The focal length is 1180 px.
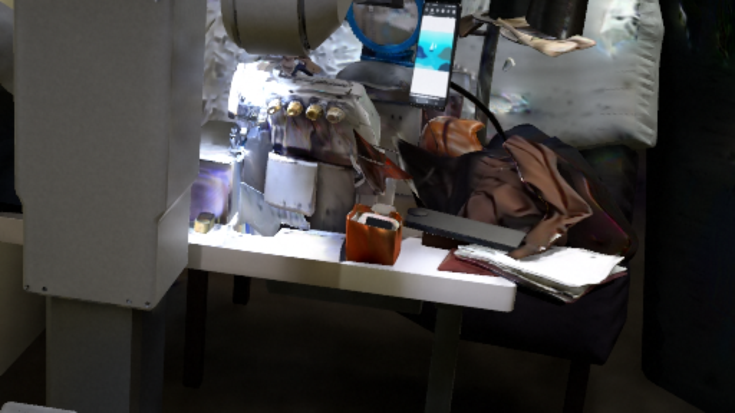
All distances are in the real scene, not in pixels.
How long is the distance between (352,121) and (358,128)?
13 mm

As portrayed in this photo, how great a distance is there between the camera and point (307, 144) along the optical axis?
5.516 feet

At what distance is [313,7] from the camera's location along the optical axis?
1.036m

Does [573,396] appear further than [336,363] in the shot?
No

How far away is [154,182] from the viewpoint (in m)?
1.360

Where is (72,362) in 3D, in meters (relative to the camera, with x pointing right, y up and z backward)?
(-0.368, -0.194, -1.472)

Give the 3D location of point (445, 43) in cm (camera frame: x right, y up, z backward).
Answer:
(11.2, 23.4, -169.7)

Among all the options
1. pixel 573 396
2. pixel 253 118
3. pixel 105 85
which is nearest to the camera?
pixel 105 85

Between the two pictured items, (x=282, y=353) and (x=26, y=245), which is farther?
(x=282, y=353)

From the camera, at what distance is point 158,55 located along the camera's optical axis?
4.298 feet

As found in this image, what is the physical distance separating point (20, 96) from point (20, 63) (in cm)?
3.9

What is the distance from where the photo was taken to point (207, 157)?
1.663m

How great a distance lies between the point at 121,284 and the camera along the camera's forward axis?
1409 millimetres

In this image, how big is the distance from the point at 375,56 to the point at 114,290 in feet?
2.101

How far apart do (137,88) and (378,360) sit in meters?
1.726

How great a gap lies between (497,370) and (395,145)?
51.62 inches

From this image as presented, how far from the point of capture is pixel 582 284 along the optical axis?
1.527m

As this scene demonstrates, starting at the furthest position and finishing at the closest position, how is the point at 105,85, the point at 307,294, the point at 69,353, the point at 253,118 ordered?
the point at 307,294, the point at 253,118, the point at 69,353, the point at 105,85

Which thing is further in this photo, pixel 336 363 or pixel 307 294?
pixel 336 363

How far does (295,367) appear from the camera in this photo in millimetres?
2871

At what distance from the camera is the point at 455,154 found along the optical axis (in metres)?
1.857

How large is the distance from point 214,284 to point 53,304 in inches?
72.74

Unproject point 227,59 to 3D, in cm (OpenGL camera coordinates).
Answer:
(-28.4, 29.8, -239.4)
